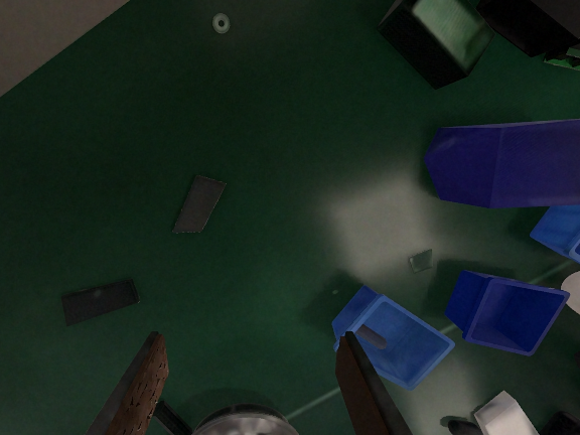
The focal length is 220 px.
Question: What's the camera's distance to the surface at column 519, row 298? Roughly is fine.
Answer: 40 cm

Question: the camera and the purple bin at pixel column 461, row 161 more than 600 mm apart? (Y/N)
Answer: N

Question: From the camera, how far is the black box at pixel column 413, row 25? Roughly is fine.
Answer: 25 cm

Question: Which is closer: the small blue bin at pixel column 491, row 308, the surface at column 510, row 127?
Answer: the surface at column 510, row 127

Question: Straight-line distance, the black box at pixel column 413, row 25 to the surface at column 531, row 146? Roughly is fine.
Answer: 18 cm

